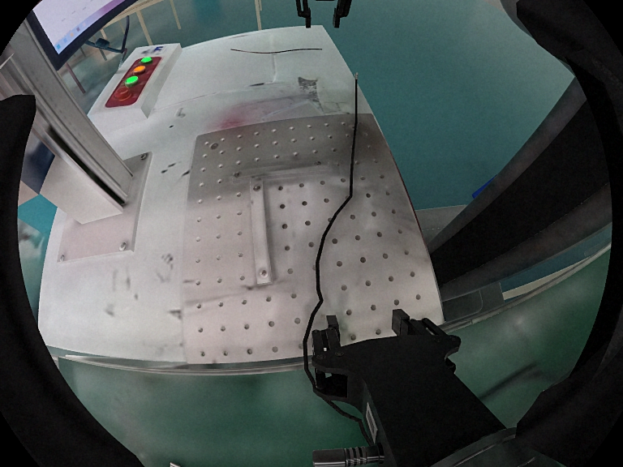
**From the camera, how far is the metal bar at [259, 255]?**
25 cm

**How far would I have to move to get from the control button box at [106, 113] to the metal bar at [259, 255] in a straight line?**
43 cm

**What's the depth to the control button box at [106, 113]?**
32 cm

